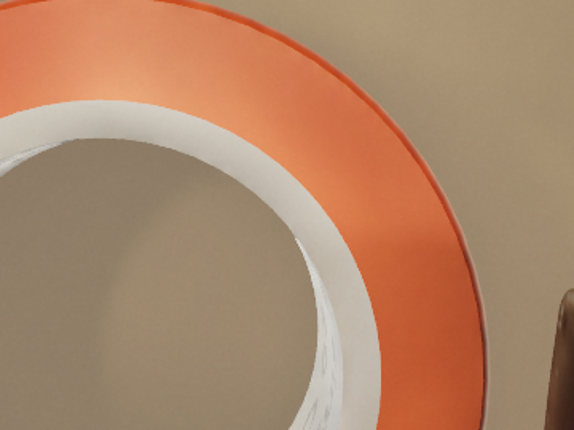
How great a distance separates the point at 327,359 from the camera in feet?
0.30

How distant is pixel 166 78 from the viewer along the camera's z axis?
3.07 inches

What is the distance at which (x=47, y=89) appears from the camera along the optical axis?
0.254 feet

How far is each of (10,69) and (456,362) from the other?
3.5 centimetres

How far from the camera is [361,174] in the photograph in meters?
0.08

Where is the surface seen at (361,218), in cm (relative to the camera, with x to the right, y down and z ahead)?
(0.5, 0.0, 7.9)

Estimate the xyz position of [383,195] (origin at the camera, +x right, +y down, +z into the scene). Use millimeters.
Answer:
(6, -1, 79)

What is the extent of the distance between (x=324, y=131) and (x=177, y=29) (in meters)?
0.01

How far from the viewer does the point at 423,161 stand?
8.0 cm

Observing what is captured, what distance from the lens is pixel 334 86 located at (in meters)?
0.08

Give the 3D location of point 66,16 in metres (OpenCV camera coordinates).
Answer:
(-0.014, -0.013, 0.077)

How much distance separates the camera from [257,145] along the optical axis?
0.258ft

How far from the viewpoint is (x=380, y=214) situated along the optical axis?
79mm

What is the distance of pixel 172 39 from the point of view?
0.255 feet
